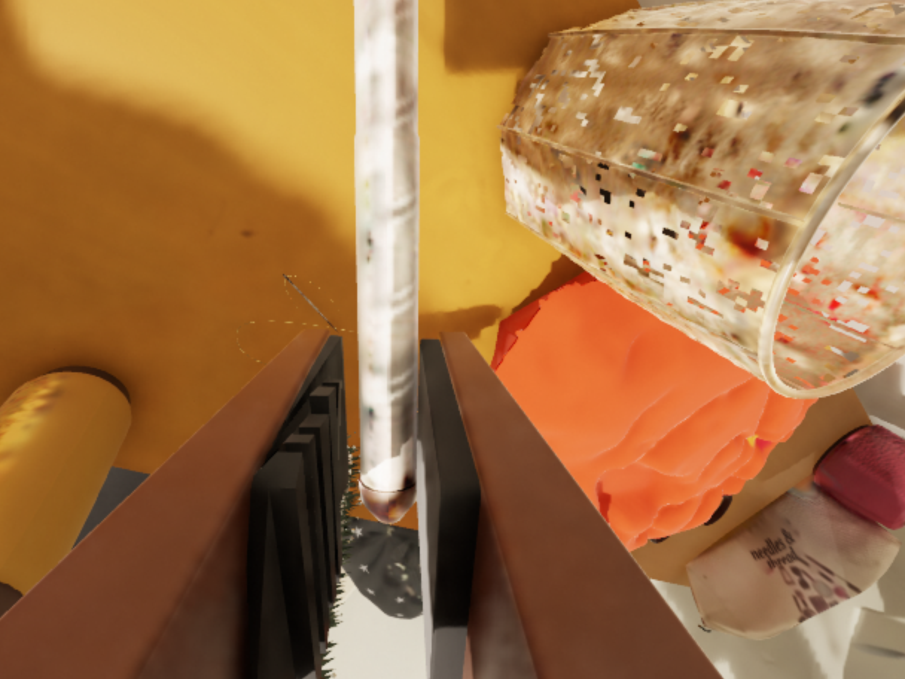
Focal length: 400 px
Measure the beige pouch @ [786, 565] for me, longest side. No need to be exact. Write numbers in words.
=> twenty-two centimetres
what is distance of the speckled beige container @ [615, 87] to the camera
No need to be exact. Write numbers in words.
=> twelve centimetres
